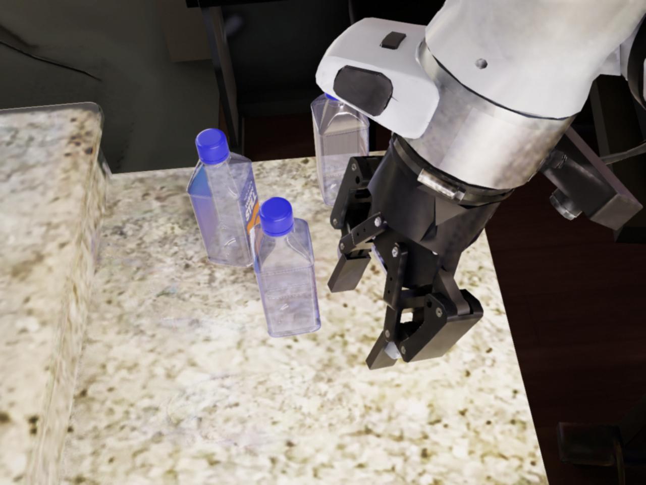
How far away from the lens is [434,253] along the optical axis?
1.321ft

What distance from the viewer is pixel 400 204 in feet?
1.27

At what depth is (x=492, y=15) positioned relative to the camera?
30.5cm

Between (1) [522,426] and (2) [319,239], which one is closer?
(1) [522,426]

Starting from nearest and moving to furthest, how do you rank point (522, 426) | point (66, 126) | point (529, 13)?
point (529, 13) < point (522, 426) < point (66, 126)

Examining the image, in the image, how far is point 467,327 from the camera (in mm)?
409

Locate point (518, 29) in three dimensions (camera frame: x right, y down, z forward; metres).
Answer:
(0.085, -0.092, 0.300)

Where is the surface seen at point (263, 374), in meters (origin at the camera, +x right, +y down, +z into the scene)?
(-0.063, 0.140, 0.736)

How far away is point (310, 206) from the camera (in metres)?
0.88

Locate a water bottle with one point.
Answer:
(281, 257)

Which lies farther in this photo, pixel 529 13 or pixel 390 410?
pixel 390 410

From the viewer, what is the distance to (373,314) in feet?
2.54

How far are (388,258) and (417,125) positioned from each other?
119 mm

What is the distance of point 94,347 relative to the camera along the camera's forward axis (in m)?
0.77

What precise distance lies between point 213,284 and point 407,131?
0.50 m

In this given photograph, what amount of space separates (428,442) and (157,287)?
357 mm

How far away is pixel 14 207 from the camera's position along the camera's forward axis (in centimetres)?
74.6

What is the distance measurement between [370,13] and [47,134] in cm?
111.3
